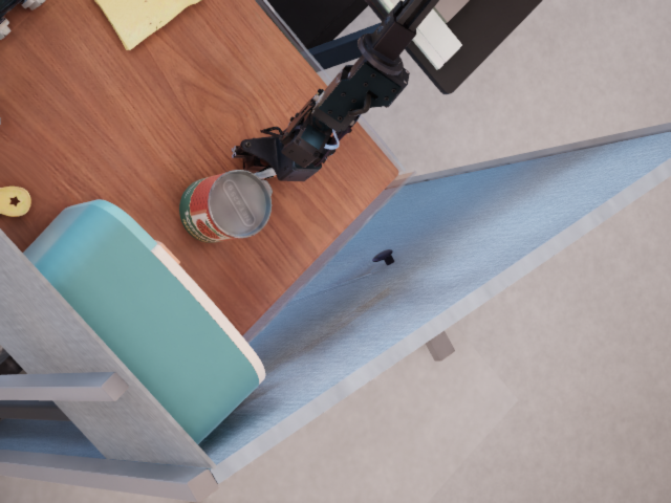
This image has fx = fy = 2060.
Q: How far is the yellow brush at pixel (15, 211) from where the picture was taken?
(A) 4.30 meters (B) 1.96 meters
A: B
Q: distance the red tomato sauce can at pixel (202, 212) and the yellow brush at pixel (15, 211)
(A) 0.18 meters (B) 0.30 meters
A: A
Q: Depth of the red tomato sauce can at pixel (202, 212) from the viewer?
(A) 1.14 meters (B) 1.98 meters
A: B
